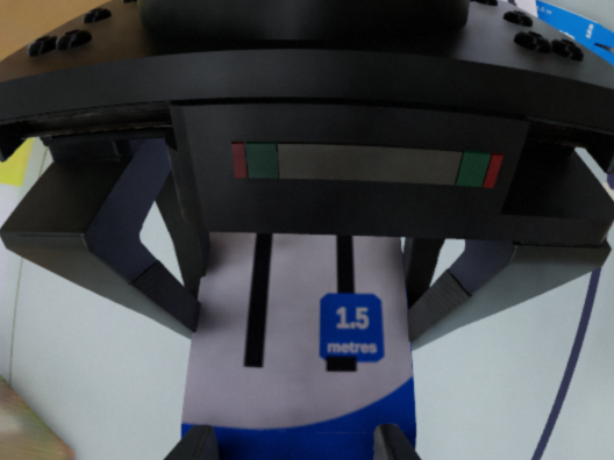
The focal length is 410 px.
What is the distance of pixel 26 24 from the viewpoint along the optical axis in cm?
22.9

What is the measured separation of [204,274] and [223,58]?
0.088 metres

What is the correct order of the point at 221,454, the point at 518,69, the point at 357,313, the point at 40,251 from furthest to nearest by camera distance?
the point at 357,313 > the point at 221,454 > the point at 40,251 > the point at 518,69

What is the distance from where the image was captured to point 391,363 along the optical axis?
0.107 meters

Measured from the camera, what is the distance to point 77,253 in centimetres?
6.2

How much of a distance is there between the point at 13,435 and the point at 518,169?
53.9cm

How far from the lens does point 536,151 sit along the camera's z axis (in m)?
0.066

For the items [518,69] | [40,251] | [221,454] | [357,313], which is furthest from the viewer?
[357,313]

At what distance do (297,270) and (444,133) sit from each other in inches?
3.29

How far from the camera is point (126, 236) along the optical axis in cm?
7.4

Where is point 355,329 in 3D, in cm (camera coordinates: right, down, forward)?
(1.4, 2.8, 11.3)

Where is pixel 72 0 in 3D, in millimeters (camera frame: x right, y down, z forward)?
(-184, -184, 253)

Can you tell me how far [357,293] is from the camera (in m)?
0.119

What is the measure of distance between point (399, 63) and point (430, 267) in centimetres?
8.6

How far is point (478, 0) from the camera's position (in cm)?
7.7

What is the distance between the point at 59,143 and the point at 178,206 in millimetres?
48

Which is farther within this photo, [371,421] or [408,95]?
[371,421]

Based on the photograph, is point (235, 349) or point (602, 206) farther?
point (235, 349)

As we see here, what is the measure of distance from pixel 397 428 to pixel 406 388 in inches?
0.65

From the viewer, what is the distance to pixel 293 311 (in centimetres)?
11.6

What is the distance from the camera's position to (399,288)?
4.72 inches

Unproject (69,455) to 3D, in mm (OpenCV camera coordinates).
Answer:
(-274, 257, 367)

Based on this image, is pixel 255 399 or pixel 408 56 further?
pixel 255 399
